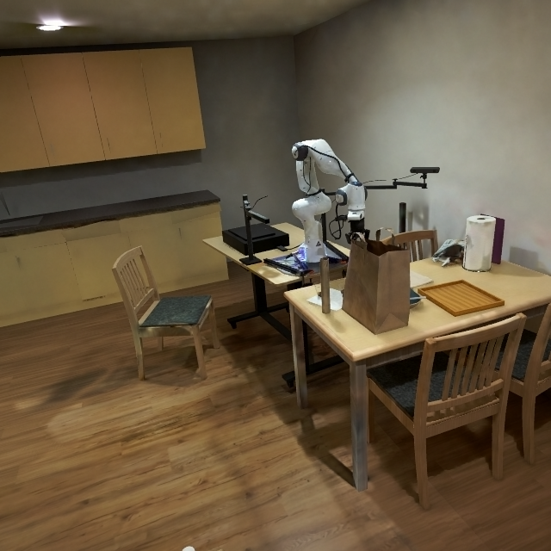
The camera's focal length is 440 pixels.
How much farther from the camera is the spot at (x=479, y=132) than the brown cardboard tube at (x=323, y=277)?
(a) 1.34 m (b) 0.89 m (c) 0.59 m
c
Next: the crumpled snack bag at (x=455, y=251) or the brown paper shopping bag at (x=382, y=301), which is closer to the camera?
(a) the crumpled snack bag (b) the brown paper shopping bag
b
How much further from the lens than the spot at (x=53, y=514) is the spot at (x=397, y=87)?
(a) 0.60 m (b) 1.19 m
b
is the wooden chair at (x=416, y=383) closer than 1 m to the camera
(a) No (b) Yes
a
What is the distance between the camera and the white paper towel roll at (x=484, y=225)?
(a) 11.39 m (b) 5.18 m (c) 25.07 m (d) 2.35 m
d
